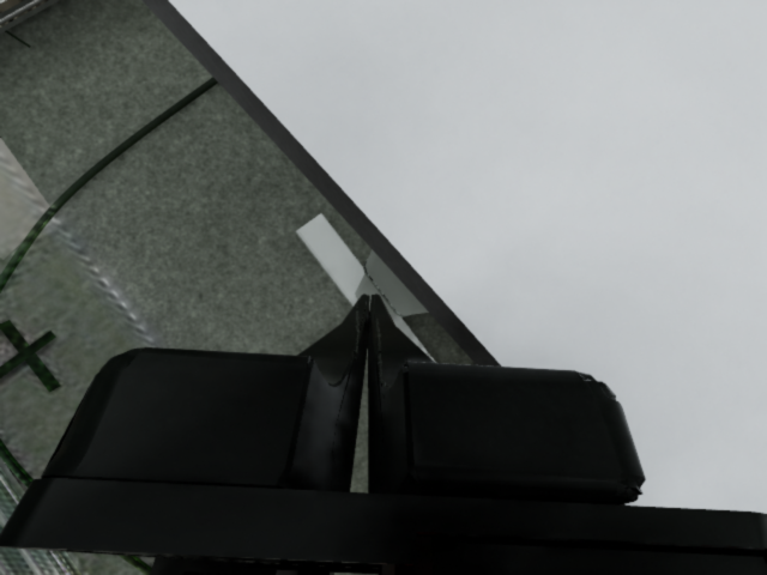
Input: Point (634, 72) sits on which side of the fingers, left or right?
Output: Right.
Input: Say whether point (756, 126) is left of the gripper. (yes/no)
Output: No.
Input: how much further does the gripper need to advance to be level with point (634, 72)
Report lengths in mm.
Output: About 22 millimetres.
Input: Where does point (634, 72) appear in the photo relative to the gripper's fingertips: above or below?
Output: Above.
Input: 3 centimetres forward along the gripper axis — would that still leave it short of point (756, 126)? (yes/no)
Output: No.
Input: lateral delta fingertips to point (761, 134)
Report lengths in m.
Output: Right by 0.105 metres.
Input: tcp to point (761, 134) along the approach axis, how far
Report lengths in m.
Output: About 0.013 metres.
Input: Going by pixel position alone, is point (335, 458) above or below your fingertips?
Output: Below.
